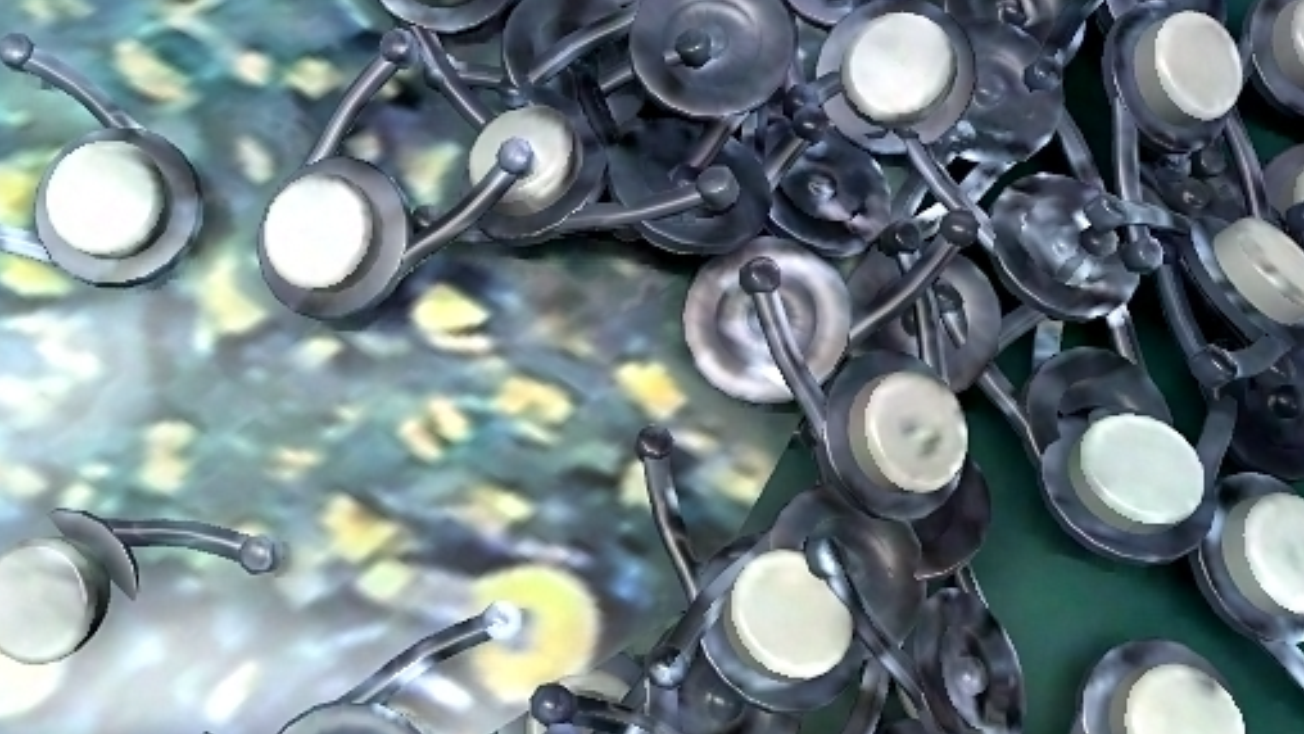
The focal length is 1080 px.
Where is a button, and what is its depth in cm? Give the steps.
Location: (791, 632)
Edges: (732, 583), (829, 703)
Size in the image = √((829 - 732)² + (703 - 583)²) = 154 px
True size ≈ 1.4 cm
Distance from the camera = focal length · true size / size in the image = 1080 · 1.4 / 154 = 9.8 cm
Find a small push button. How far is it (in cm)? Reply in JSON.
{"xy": [314, 263], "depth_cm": 10.5}
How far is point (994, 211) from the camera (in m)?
0.11
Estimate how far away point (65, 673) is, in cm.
10.0
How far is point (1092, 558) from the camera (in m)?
0.12
